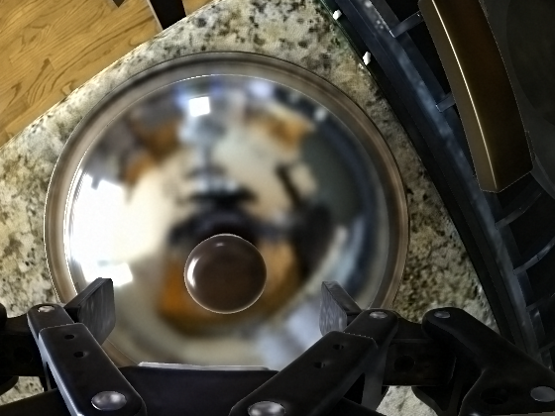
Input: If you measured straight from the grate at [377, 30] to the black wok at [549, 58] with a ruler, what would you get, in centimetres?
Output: It's about 15.3 cm.
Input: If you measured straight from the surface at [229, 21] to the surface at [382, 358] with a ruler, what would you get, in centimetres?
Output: It's about 23.1 cm.
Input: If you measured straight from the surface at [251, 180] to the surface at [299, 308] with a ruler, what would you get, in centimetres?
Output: It's about 8.5 cm.
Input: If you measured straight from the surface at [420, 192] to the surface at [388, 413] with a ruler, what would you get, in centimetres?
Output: It's about 19.4 cm.
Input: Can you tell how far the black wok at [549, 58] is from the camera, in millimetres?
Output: Around 228 mm.
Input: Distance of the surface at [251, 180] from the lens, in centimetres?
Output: Its depth is about 21.4 cm.
